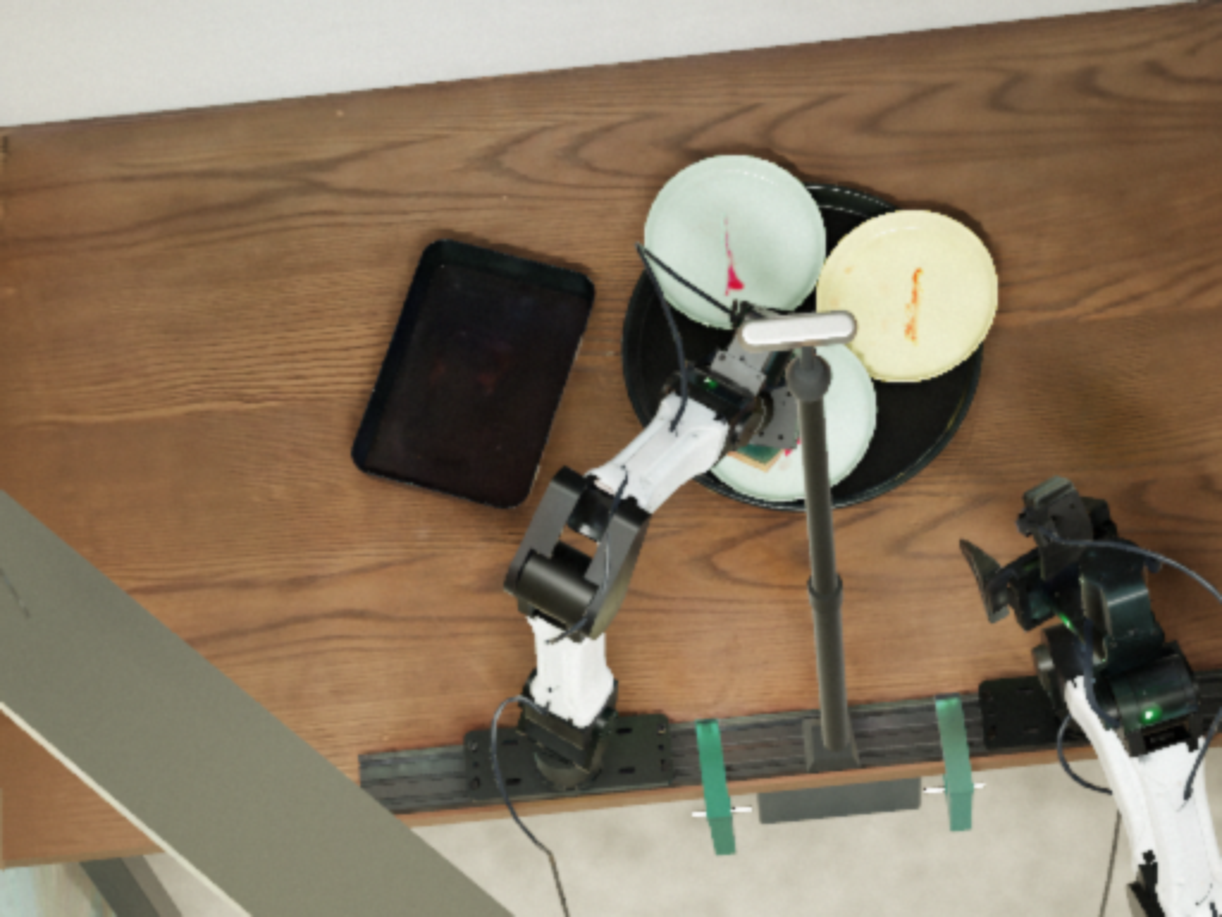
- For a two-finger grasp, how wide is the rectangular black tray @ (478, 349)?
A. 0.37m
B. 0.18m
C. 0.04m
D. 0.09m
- B
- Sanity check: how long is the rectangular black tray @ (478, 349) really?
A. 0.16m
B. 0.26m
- B
